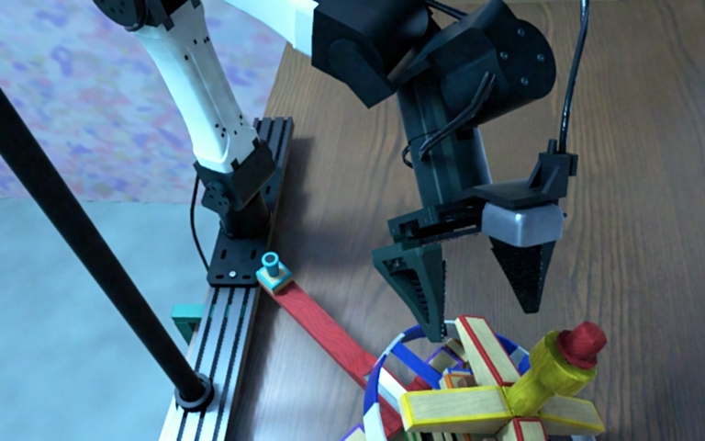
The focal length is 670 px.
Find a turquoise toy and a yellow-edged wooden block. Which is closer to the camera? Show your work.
Turquoise toy: at (275, 277), depth: about 80.0 cm
Yellow-edged wooden block: at (480, 401), depth: about 59.6 cm
Depths: 59.6 < 80.0
Closer to the camera: yellow-edged wooden block
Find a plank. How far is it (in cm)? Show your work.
Pixel: (320, 332)
Opposite edges: (311, 337), (330, 318)
Size in the image = sqrt((330 - 311)^2 + (337 - 318)^2) = 27 px
True size: about 3.1 cm
Depth = focal length * true size / size in the image = 670 * 3.1 / 27 = 76.9 cm
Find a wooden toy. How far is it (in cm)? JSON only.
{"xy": [573, 356], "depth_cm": 55.2}
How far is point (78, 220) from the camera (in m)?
0.508
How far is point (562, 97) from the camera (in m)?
1.065
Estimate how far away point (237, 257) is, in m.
0.858
